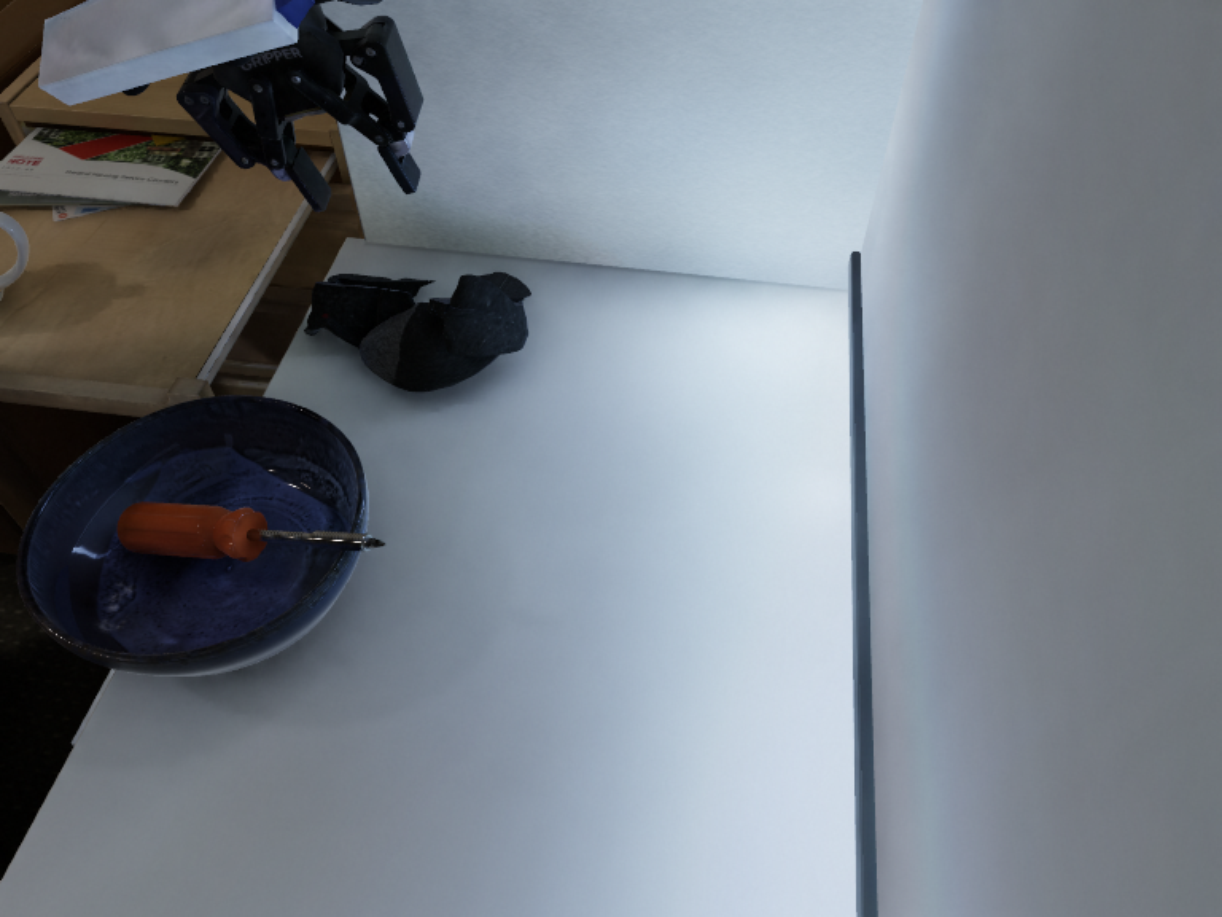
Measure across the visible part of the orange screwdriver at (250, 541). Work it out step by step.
Real span ≈ 2.8 cm
Endpoints: (249, 561), (253, 511)
Span in pixels = √((253 − 249)² + (561 − 511)²) = 50 px
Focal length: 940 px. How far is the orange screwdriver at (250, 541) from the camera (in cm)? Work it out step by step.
Depth = focal length × real span ÷ span in pixels = 940 × 2.8 ÷ 50 = 52.6 cm
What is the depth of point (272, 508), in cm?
58.9
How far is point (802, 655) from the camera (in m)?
0.537
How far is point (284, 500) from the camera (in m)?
0.590
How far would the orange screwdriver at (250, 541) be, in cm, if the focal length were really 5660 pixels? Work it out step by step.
Depth = focal length × real span ÷ span in pixels = 5660 × 2.8 ÷ 50 = 317.0 cm
